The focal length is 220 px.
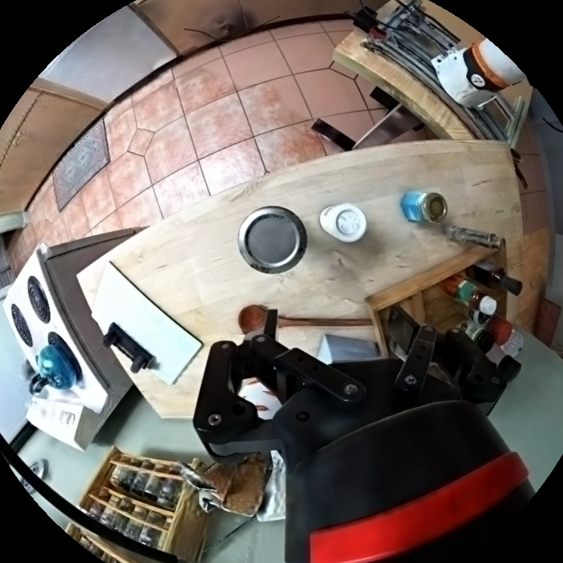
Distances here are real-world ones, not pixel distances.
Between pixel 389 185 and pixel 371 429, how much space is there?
1.349 feet

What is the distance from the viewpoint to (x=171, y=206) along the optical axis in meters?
1.262

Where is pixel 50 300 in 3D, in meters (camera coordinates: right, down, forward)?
(-0.769, 0.051, 0.459)

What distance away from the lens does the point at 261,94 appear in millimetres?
1028

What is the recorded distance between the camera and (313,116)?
106.4cm

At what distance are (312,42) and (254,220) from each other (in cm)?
169.4

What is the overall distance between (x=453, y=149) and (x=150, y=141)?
162.0 cm

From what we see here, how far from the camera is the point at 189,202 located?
1.253 m

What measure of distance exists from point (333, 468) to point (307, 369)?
0.049m

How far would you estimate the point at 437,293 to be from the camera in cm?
39.5

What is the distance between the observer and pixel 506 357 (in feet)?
0.933

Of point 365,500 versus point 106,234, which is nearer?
point 365,500

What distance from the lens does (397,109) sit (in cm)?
47.0

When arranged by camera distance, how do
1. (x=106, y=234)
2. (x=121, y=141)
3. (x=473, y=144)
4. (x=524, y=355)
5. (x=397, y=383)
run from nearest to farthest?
(x=397, y=383) < (x=473, y=144) < (x=524, y=355) < (x=106, y=234) < (x=121, y=141)

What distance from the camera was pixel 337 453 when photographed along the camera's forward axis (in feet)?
0.133

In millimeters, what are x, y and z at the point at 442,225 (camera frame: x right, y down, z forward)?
(324, -117, 361)

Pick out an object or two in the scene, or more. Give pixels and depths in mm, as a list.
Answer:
- white board (111, 305): 443 mm
- white shaker bottle (345, 220): 271 mm
- blue kettle (53, 367): 453 mm

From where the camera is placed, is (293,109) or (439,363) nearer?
(439,363)
